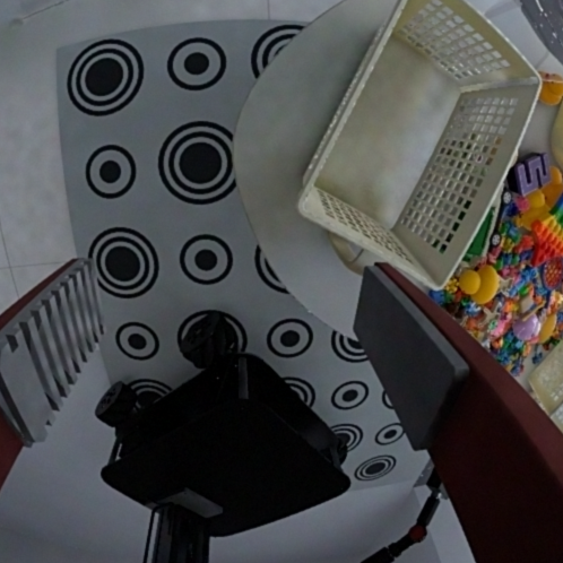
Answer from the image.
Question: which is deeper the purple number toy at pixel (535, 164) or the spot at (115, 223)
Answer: spot at (115, 223)

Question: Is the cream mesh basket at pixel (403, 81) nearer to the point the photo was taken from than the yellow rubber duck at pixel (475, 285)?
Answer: yep

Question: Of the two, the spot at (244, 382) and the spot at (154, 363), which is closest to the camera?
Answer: spot at (244, 382)

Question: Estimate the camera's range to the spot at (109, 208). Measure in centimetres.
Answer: 74.4

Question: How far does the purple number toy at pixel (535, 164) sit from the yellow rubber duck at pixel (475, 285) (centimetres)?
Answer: 17.8

